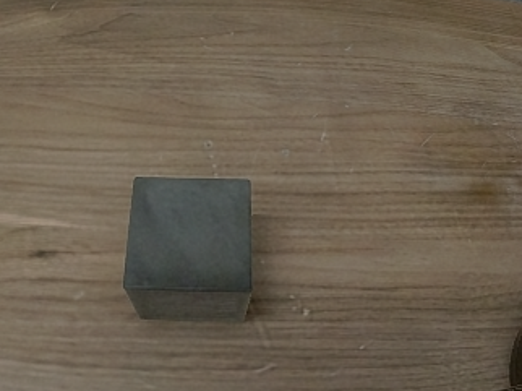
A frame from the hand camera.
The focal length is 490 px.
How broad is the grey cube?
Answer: 51 mm
